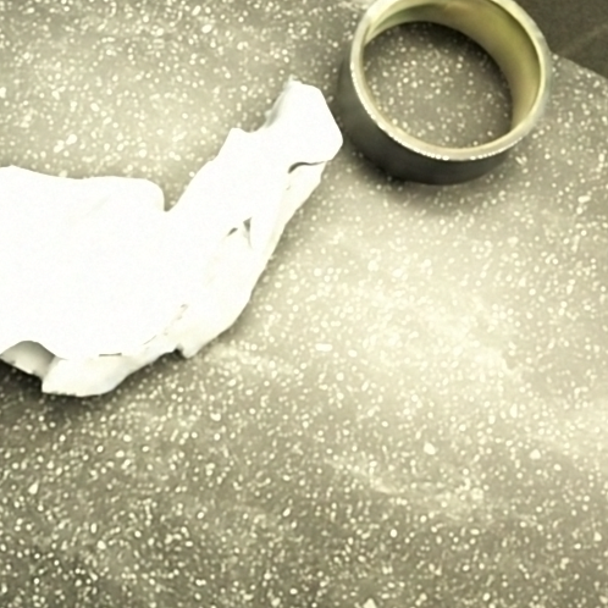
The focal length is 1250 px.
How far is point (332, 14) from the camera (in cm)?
59.8
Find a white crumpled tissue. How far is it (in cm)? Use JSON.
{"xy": [51, 316], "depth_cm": 51.8}
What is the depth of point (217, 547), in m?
0.55
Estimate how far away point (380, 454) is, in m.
0.56
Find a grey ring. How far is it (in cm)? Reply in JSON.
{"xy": [495, 29], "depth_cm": 57.1}
